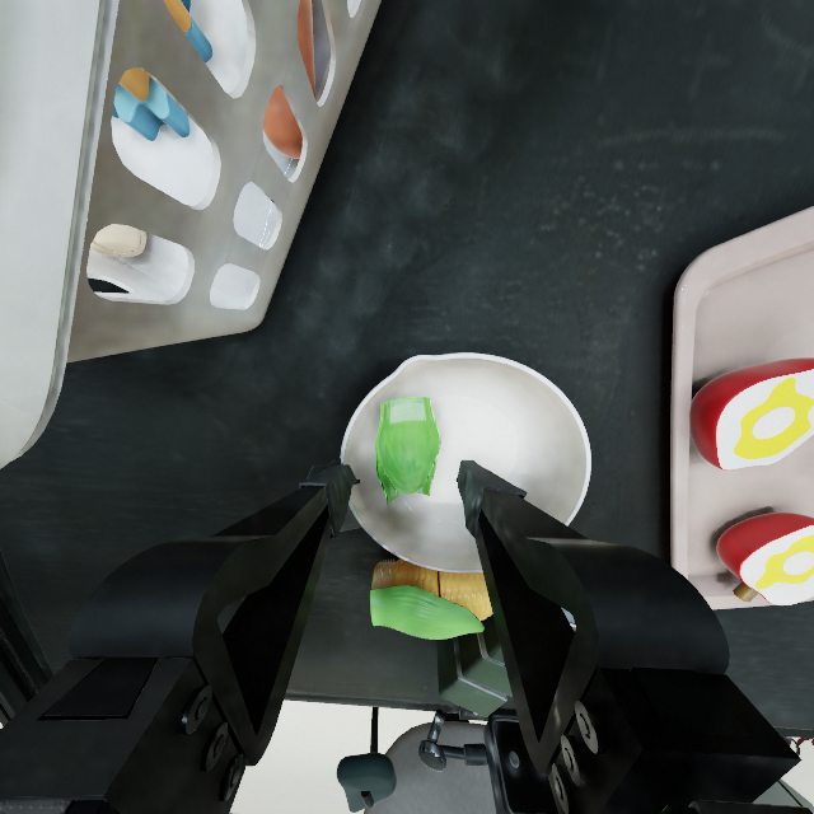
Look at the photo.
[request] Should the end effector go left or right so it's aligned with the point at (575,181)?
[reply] Pretty sure it's right.
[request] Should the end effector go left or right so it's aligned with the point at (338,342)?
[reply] Pretty sure it's left.
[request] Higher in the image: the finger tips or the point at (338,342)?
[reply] In the image, the point at (338,342) appears higher than the finger tips.
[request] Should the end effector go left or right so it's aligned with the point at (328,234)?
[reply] Pretty sure it's left.
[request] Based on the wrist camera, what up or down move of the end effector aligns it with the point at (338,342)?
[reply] Around 5.9 cm up, I think.
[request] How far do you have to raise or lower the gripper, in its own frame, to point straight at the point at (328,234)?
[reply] That's 11.0 cm up, gripper frame.
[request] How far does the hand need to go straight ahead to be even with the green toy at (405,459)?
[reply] Estimated 2.1 cm.
